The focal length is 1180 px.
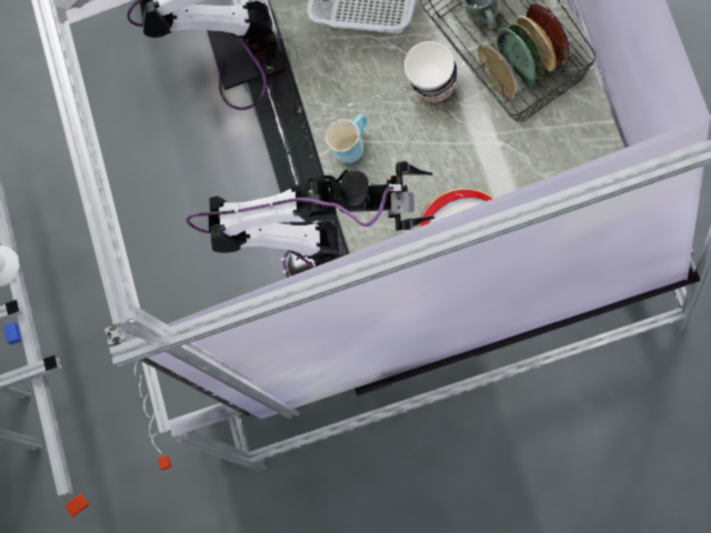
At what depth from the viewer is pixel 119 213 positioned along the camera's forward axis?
3.008 metres

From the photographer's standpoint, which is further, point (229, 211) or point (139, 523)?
point (139, 523)

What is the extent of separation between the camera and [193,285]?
9.578 feet

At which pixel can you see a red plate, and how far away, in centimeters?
(460,193), 278.7 centimeters

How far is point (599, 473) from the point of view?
3.384 m

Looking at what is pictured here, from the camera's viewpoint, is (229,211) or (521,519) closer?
(229,211)

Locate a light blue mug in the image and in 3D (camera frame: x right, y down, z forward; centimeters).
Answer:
(342, 132), at (-3.2, -33.0, 291.0)

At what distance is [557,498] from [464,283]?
1.299 m

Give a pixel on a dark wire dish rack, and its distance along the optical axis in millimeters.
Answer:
(538, 101), 2764 millimeters

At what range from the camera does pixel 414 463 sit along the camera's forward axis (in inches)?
137.30

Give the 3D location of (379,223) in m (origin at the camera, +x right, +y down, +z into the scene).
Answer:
(0.058, -0.104, 2.876)

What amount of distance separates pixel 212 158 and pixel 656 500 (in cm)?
157.0

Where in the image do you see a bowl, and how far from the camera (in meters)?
[421,67], 2.880 meters

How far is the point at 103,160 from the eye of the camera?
10.026ft

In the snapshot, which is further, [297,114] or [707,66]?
[707,66]

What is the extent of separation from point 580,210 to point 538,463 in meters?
1.469

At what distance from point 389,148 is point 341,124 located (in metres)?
0.138

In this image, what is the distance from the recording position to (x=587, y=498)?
3373 mm

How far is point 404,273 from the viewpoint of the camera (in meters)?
2.142

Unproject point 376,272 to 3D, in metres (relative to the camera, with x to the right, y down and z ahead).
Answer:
(0.034, 0.010, 1.937)

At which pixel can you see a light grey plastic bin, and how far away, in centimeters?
(317, 17), 296.3 centimeters

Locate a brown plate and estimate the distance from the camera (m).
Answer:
(499,61), 2.827 m

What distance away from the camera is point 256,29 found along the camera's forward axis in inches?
114.70
